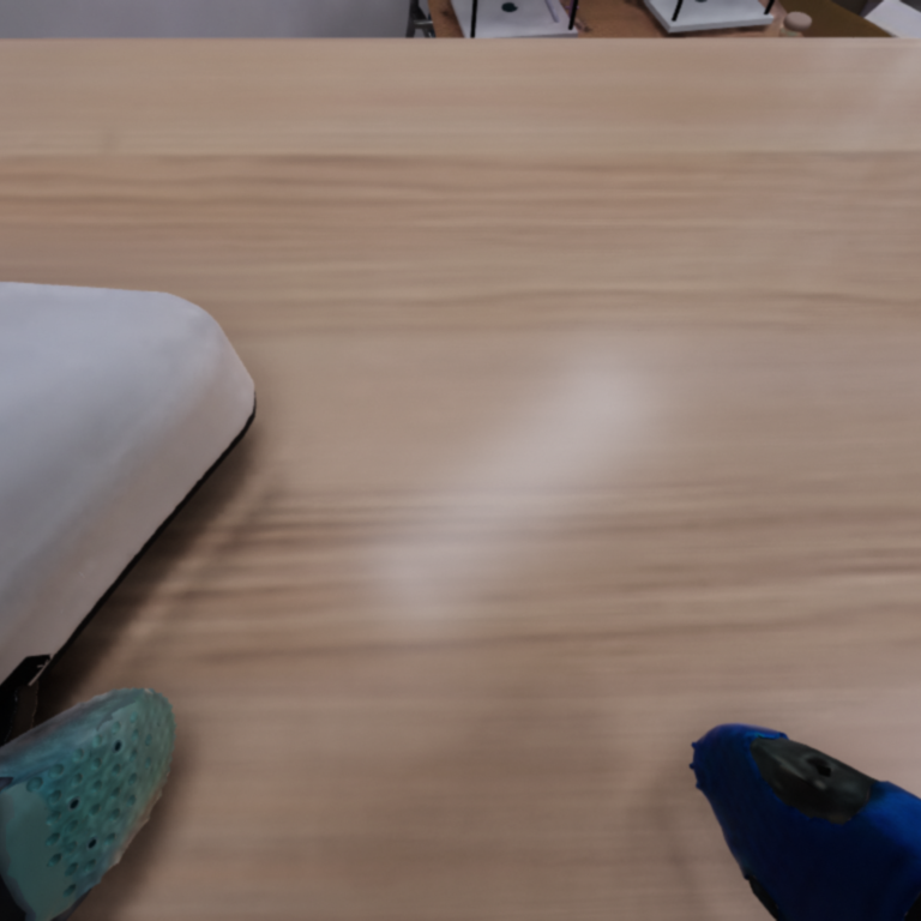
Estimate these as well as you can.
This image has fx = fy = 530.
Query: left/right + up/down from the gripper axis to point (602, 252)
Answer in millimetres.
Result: 57 right, 78 up
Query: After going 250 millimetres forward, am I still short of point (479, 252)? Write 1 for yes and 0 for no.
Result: 0
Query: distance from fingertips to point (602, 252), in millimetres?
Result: 143
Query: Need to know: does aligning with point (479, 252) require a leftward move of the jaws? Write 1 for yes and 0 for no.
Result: 0
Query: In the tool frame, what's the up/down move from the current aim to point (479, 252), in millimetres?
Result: 78 up
